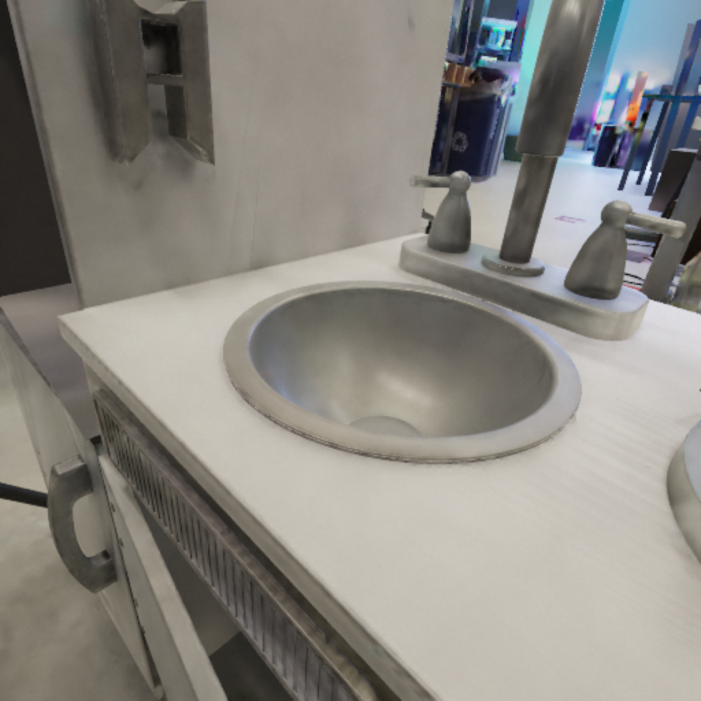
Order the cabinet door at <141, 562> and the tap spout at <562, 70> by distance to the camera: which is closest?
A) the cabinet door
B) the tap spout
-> B)
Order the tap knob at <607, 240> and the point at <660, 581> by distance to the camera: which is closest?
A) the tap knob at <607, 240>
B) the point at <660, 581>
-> B)
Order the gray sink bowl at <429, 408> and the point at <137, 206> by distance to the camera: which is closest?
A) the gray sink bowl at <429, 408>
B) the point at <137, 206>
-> B)
